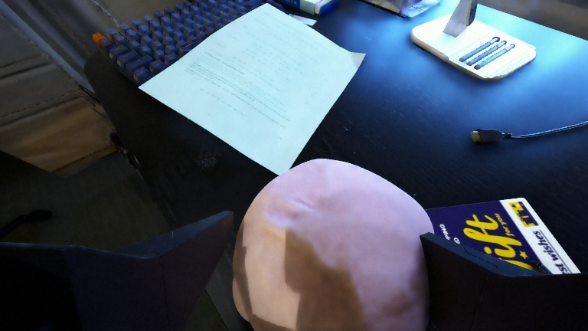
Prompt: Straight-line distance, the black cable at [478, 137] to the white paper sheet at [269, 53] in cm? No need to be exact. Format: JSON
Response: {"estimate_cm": 32}

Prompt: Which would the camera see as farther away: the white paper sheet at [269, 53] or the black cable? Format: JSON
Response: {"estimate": "white paper sheet"}

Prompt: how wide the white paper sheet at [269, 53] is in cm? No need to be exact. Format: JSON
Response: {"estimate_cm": 23}

